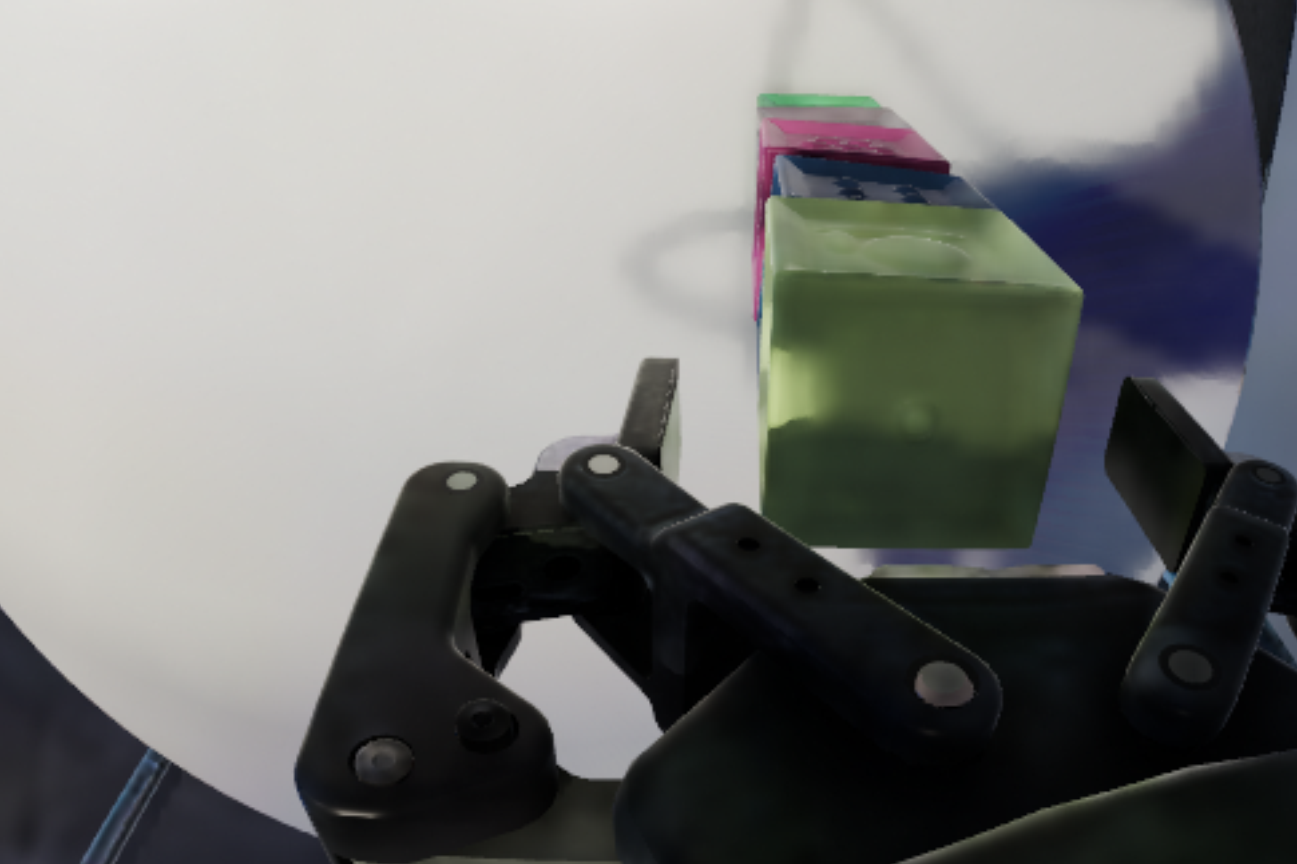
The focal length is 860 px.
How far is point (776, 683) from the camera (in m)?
0.08
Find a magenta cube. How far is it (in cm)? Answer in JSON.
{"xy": [822, 143], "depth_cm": 25.6}
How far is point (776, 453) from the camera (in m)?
0.15
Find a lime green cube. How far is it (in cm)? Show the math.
Location: (899, 426)
Edge pixels: (759, 370), (1066, 383)
Size in pixels = sqrt((1066 - 759)**2 + (383 - 370)**2) = 307 px
Real size ~ 5.4 cm
Distance = focal length * real size / size in pixels = 860 * 5.4 / 307 = 15.1 cm
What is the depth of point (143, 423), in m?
0.47
